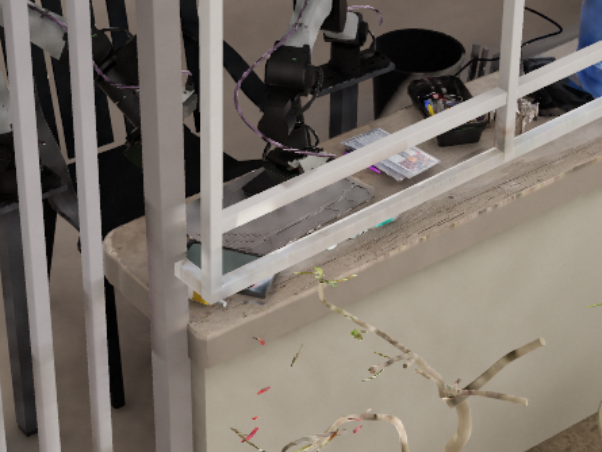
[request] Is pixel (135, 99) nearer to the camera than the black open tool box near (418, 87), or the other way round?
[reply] pixel (135, 99)
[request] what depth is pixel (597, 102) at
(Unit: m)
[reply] around 3.25 m
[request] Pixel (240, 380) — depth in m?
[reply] around 3.03 m
